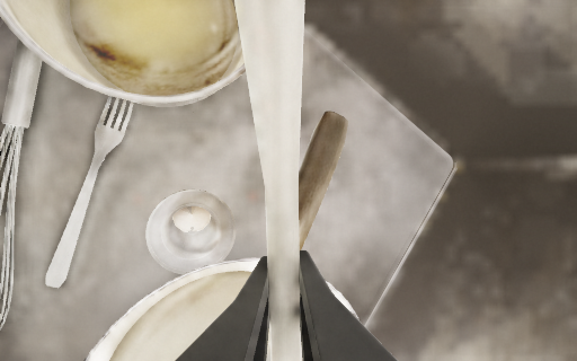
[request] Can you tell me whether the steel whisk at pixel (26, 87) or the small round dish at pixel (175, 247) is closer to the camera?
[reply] The steel whisk.
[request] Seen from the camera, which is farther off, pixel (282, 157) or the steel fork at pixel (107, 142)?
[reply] The steel fork at pixel (107, 142).
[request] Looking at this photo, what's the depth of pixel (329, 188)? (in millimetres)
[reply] 391 millimetres.
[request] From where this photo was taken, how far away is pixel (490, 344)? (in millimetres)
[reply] 285 millimetres.
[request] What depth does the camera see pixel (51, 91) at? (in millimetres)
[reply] 294 millimetres.
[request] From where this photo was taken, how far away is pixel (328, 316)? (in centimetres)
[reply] 7.8 centimetres.
